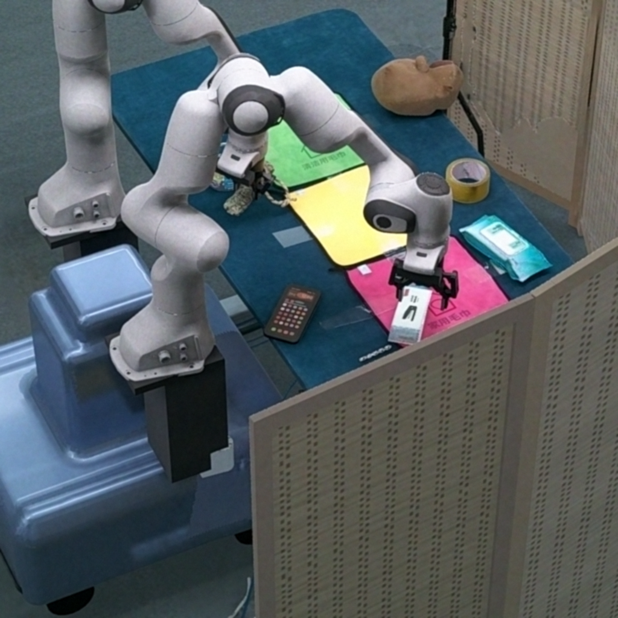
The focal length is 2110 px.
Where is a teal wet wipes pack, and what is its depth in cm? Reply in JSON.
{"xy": [523, 261], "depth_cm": 466.2}
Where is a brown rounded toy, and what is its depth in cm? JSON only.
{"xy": [445, 78], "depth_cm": 501.3}
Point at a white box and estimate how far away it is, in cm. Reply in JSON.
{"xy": [413, 315], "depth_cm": 452.6}
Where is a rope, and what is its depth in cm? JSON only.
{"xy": [240, 197], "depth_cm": 476.1}
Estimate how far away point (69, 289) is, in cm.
461.7
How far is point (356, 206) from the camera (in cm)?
484.9
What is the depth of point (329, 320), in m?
4.587
